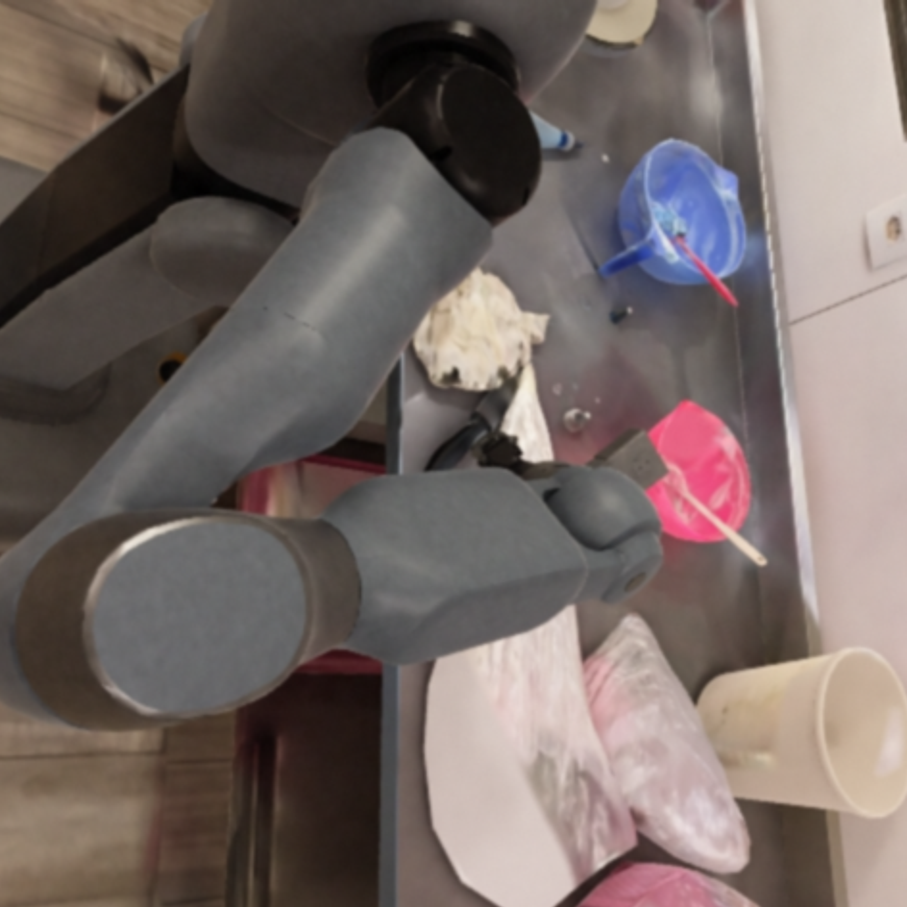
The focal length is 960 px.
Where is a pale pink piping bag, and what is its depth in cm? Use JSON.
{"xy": [660, 758], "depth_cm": 105.7}
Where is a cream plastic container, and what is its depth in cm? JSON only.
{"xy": [819, 706], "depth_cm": 102.9}
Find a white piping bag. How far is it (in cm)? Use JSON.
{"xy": [521, 842], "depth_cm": 95.3}
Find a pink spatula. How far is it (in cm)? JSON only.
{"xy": [681, 227], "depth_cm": 130.2}
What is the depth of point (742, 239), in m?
1.330
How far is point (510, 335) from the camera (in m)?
1.095
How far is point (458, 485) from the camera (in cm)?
58.2
